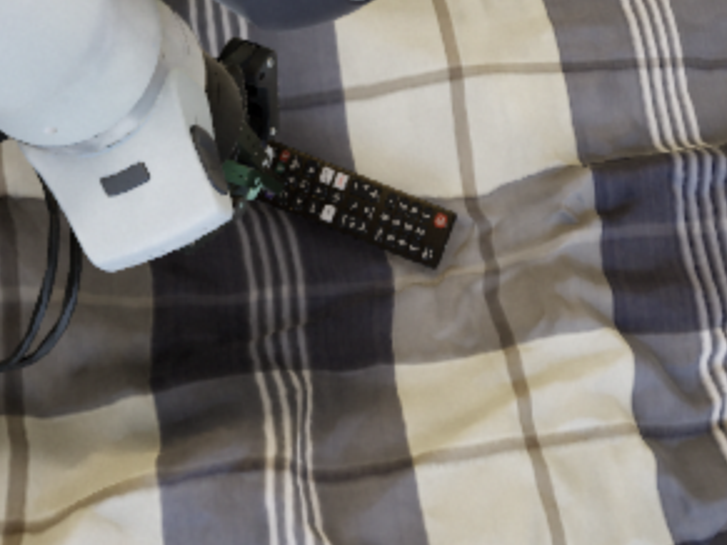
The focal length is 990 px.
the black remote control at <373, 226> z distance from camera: 68.2 cm
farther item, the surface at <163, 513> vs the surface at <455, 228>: The surface at <455, 228>
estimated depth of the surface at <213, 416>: 61.1 cm
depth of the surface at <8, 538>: 55.9 cm
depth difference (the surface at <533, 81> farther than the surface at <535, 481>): 10.3 cm
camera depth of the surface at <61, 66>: 38.4 cm
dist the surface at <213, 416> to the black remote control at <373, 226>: 16.8 cm
